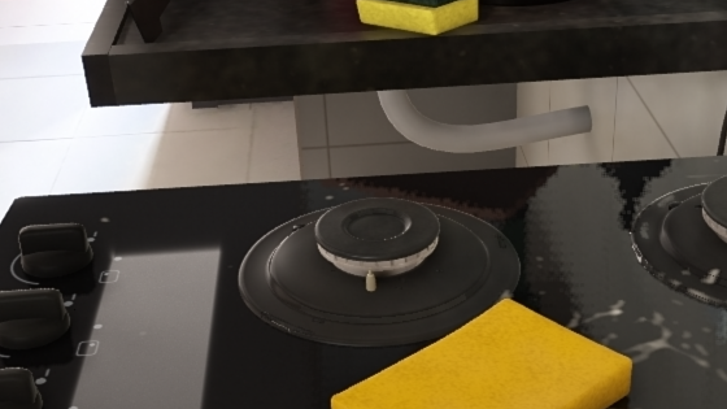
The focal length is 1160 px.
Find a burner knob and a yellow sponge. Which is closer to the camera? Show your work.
Burner knob: pixel (39, 248), depth ≈ 66.8 cm
Yellow sponge: pixel (499, 399), depth ≈ 52.2 cm
Compare the depths: 52.2 < 66.8
Closer to the camera: yellow sponge
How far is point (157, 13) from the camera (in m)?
0.950
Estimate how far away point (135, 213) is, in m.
0.728
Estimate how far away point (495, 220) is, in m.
0.707
